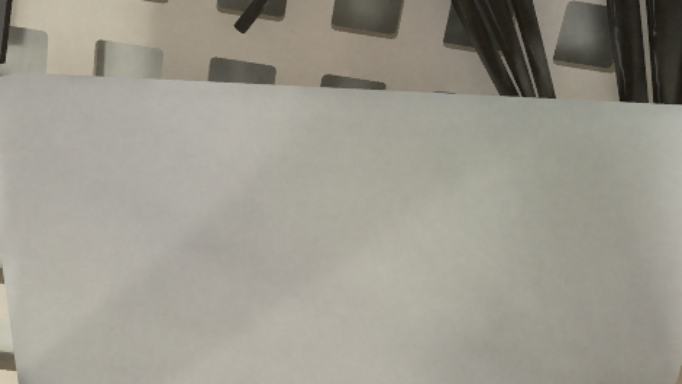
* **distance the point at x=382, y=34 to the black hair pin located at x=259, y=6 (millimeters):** 16
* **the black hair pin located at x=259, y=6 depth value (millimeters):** 127
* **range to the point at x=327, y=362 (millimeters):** 113
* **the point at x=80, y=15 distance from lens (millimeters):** 129
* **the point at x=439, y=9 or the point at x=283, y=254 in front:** point at x=283, y=254
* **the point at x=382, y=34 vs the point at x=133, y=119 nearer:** point at x=133, y=119
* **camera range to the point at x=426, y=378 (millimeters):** 114
